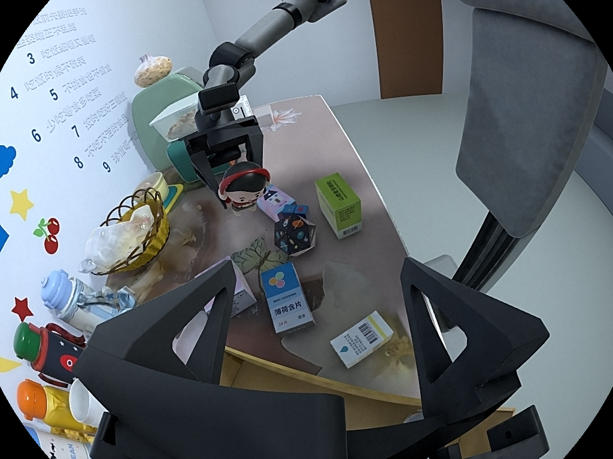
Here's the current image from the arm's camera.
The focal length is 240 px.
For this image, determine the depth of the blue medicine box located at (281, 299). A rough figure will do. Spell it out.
twelve inches
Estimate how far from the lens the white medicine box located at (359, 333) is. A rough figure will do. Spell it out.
ten inches
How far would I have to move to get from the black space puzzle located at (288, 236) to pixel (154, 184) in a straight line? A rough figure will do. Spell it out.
seventeen inches
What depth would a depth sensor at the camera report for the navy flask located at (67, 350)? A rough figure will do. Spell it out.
nine inches
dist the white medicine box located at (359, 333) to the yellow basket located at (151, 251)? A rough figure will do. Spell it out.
seventeen inches
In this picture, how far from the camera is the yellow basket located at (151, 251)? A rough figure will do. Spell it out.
seventeen inches
